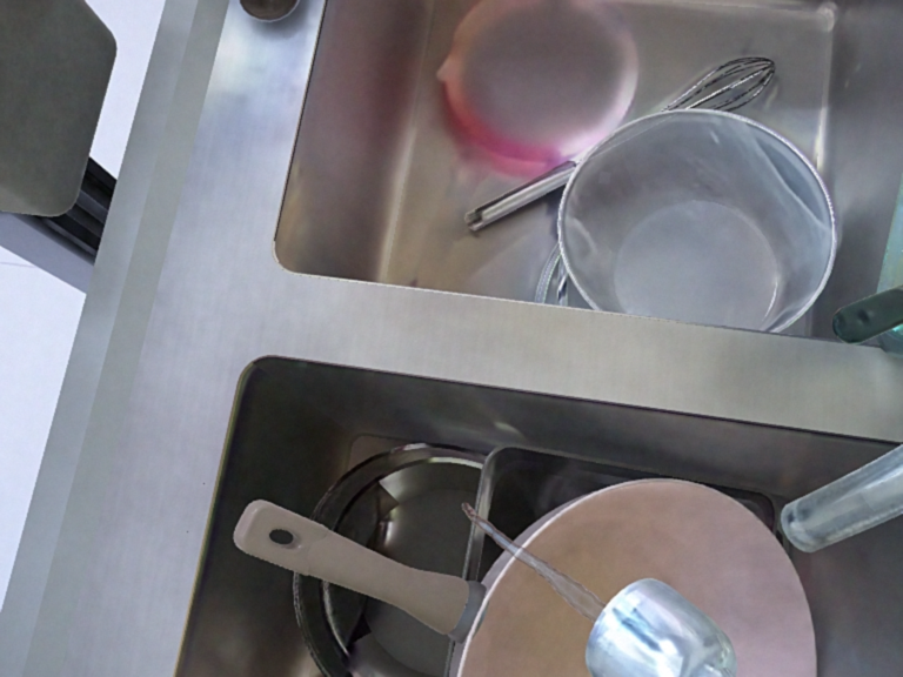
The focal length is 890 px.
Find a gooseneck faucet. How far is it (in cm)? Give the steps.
Location: (860, 496)
Opposite edges: (838, 479), (864, 529)
Size in pixels = √((864 − 838)² + (529 − 479)²) = 56 px
Actual size ≈ 1.8 cm
Distance = focal length × actual size ÷ size in pixels = 890 × 1.8 ÷ 56 = 28.6 cm
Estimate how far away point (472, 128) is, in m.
0.955
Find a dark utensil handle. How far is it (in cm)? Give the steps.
Location: (865, 326)
Opposite edges: (864, 298), (878, 334)
Size in pixels = √((878 − 864)² + (334 − 298)²) = 39 px
Actual size ≈ 2.1 cm
Distance = focal length × actual size ÷ size in pixels = 890 × 2.1 ÷ 39 = 47.9 cm
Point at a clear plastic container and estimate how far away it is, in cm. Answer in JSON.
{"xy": [769, 222], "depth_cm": 86.3}
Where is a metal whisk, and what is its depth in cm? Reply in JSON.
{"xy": [473, 221], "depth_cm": 90.9}
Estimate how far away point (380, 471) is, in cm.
80.6
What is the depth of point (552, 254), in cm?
90.0
